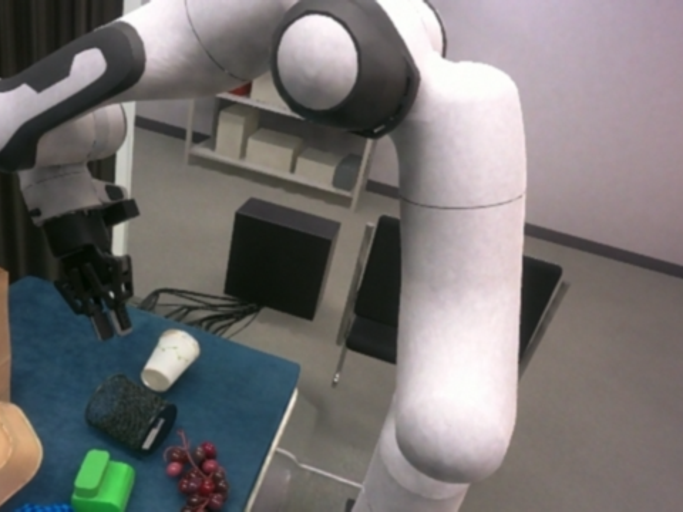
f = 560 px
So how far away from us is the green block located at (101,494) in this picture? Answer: ~69.6 centimetres
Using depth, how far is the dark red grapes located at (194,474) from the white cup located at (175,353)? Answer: ~23.5 centimetres
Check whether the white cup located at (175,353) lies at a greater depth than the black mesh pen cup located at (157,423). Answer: Yep
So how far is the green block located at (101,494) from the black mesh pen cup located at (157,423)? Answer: ~11.7 centimetres
